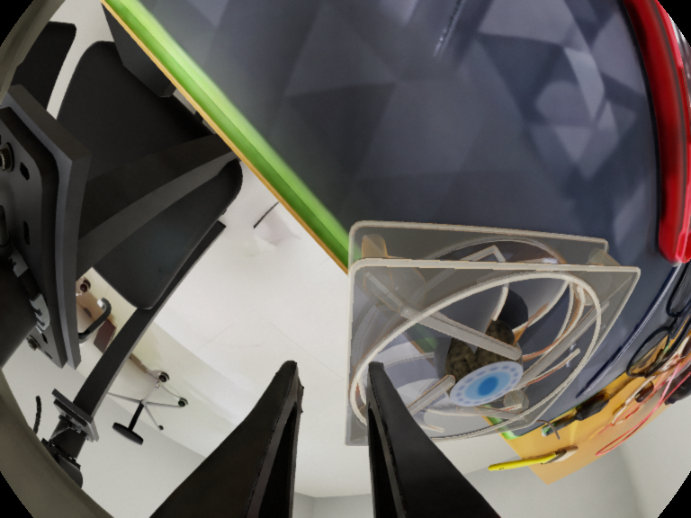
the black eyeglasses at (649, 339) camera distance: 5 inches
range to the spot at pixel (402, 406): 3 inches
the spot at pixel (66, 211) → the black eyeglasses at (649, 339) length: 15 inches
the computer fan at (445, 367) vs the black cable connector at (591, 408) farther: The black cable connector
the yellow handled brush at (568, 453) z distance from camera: 10 inches
